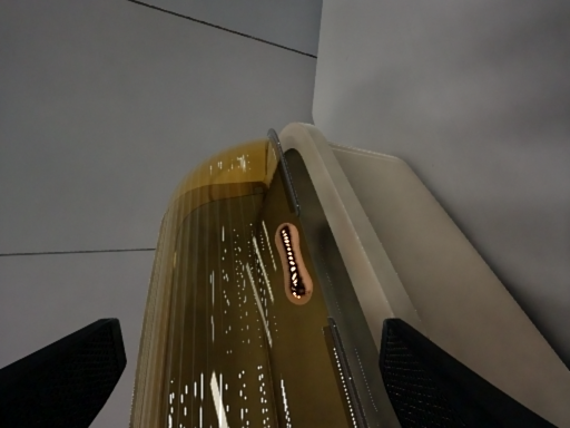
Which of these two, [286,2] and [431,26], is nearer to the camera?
[431,26]

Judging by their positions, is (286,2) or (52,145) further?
(286,2)

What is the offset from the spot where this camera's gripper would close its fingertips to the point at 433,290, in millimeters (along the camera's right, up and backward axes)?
(104, -2, -58)

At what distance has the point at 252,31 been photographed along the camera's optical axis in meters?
0.404

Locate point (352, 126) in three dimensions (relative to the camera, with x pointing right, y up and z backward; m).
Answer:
(0.105, 0.137, -0.343)

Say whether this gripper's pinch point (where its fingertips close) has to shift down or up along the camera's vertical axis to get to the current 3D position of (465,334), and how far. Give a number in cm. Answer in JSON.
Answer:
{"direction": "down", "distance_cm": 2.3}

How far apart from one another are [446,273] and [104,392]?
188 millimetres

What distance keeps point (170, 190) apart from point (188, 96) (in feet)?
0.558

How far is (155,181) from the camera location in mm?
396

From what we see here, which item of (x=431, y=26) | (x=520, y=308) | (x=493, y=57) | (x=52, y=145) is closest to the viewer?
(x=520, y=308)

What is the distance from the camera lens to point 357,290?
0.406ft

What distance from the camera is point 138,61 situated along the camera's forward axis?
356 mm

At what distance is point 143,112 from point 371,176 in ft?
1.271

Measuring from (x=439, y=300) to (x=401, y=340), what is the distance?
3.63 inches

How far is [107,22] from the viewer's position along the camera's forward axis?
334 millimetres

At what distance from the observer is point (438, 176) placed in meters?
0.218

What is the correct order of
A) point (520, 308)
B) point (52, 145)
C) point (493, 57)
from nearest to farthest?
point (520, 308)
point (493, 57)
point (52, 145)

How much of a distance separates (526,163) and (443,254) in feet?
0.290

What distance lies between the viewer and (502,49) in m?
0.173

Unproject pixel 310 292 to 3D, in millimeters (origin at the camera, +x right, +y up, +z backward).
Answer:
(12, -37, -104)

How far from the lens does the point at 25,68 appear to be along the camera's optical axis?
31.3 cm

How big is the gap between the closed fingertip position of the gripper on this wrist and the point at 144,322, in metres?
0.142

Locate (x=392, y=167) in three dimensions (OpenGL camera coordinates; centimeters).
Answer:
(11.0, 4.7, -22.4)

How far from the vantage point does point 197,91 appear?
39.2cm

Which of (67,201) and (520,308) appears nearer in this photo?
(520,308)

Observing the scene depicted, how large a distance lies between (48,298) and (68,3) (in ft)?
1.504

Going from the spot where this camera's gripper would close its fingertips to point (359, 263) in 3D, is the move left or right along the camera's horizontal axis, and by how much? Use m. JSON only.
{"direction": "right", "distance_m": 0.054}
